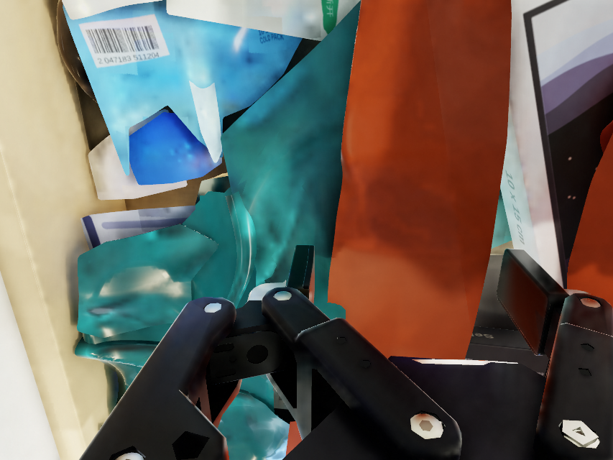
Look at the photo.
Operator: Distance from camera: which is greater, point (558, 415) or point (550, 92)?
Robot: Point (550, 92).
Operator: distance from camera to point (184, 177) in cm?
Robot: 21.0 cm.
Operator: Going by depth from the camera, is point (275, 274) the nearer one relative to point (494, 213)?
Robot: Nope.
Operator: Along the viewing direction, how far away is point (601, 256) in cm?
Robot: 15.1 cm.
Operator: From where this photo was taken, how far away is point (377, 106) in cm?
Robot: 13.7 cm.
